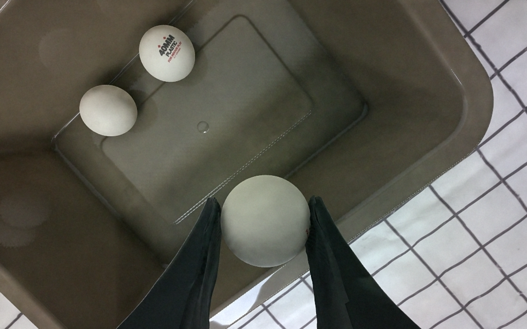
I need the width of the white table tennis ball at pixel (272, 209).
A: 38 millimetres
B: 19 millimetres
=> A: 38 millimetres
